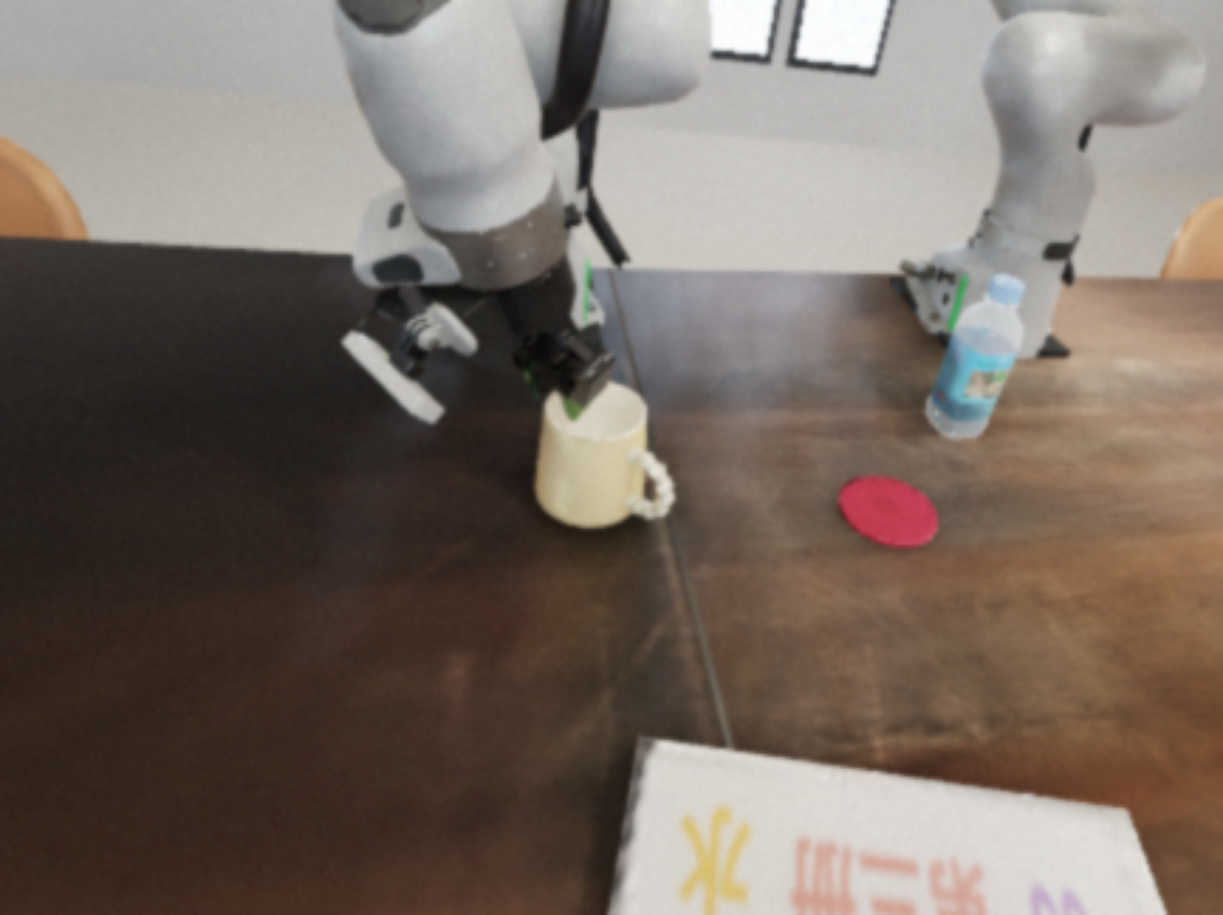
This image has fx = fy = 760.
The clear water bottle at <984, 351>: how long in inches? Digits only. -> 5.8
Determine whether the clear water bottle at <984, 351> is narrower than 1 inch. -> no
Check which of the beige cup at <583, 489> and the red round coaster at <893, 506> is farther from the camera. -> red round coaster
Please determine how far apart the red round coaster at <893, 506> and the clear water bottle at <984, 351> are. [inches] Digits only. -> 7.1
